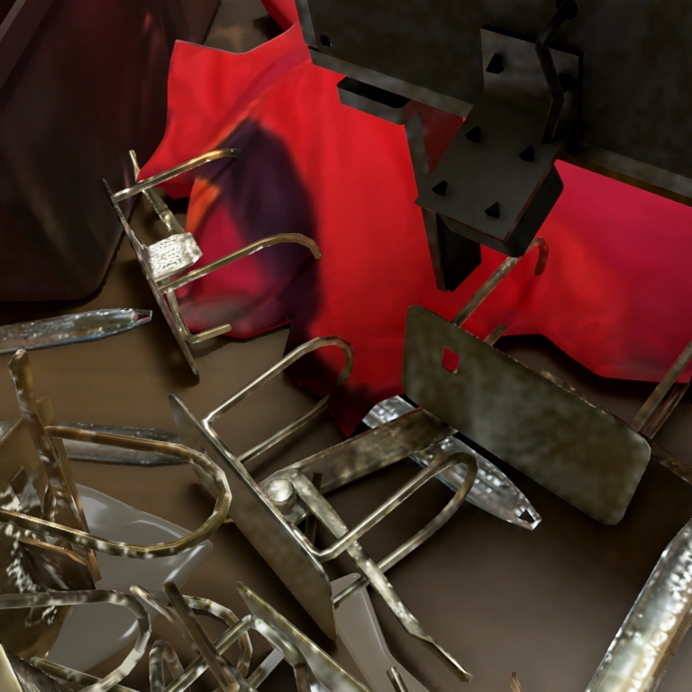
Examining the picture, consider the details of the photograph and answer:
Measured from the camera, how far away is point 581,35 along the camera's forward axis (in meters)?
0.20

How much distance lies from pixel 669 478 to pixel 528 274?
3.86 inches

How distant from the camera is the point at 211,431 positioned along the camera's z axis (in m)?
0.32

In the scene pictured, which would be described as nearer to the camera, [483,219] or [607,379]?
[483,219]

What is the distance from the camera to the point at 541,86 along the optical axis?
0.21 meters

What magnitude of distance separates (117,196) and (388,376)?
160 mm

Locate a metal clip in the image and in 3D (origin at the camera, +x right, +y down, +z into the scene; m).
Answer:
(32, 523), at (-0.090, 0.051, 0.254)

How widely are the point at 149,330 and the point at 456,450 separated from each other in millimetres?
166

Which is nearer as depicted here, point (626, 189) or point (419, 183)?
point (419, 183)

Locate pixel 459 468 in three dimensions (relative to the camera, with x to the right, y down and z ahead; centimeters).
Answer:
(4.4, 4.7, 34.1)

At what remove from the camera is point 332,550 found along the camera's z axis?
284mm

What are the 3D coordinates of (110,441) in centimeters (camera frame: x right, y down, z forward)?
(-7.5, 3.0, 28.2)

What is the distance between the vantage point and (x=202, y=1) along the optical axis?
56.3cm

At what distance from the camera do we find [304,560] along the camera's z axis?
0.28m

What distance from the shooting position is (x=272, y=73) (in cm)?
45.7

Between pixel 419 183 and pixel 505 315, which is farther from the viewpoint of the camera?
pixel 505 315

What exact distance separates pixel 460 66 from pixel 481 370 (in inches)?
4.51

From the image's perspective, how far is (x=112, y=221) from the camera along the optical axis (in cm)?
45.7
